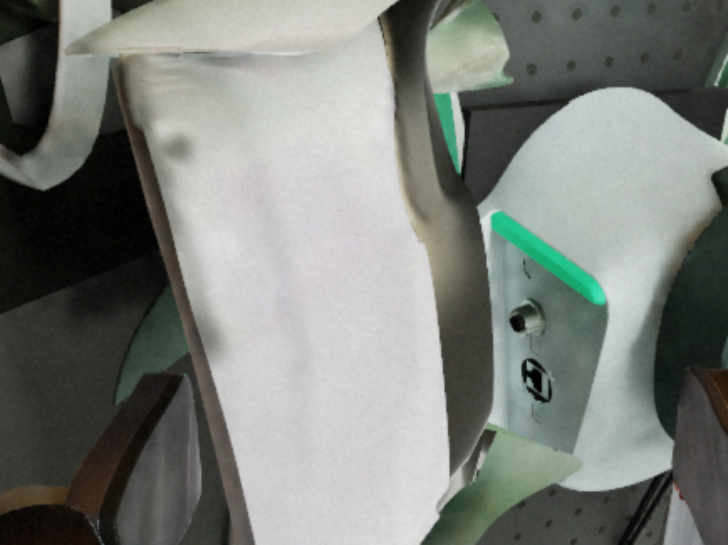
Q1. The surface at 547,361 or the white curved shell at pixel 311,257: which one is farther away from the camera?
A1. the surface at 547,361

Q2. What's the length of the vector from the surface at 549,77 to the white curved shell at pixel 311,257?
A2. 30.7 centimeters

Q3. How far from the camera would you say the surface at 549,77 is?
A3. 46.4 centimeters

